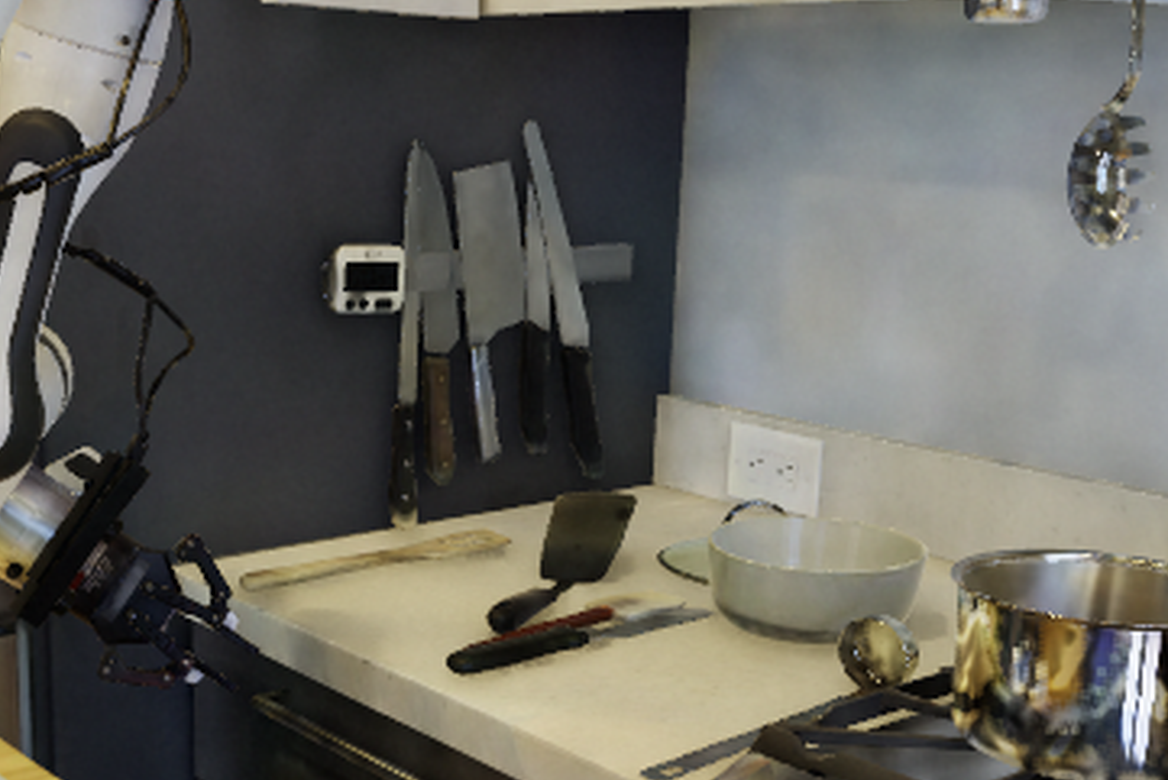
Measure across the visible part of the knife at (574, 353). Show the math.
Physical size ≈ 36.4 cm
Edges: (542, 143), (593, 478)
Size in pixels = √((593 - 542)² + (478 - 143)²) = 339 px
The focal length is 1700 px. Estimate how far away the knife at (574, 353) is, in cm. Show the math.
Distance from the camera = focal length · physical size / size in pixels = 1700 · 36.4 / 339 = 182.5 cm
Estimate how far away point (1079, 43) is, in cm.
146.6
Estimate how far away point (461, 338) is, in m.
1.73
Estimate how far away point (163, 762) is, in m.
1.64
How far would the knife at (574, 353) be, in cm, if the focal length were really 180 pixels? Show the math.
Distance from the camera = focal length · physical size / size in pixels = 180 · 36.4 / 339 = 19.3 cm
